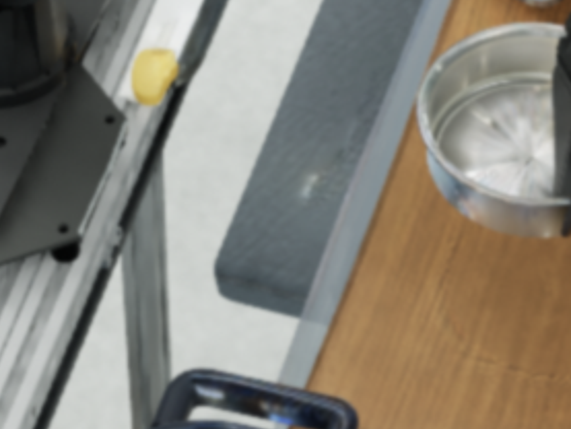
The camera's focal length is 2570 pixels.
What's the depth to the point at <310, 427> (cm)? Just the number. -> 103.1
Find the distance between the point at <13, 234> and the point at <83, 155>. In cm, please. Just the number. -> 5.2
What distance is the point at <13, 234> from the camera at (cm)? Just the number. -> 109.8
What's the as-the-crow-flies distance from the point at <370, 234> to the point at <81, 283> (cm)? Just the number. -> 12.7
For the log: distance between the point at <310, 427> and the point at <549, 361> (cm)? Just the number. -> 11.5
